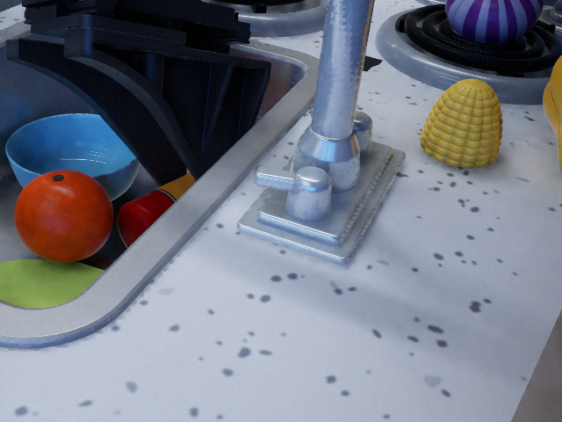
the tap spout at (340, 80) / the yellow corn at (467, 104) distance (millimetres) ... 81
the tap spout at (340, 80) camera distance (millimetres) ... 255
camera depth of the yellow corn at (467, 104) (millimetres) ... 307
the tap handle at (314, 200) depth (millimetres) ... 255
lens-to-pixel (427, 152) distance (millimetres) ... 324
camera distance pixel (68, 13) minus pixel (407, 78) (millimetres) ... -98
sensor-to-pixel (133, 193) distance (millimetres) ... 415
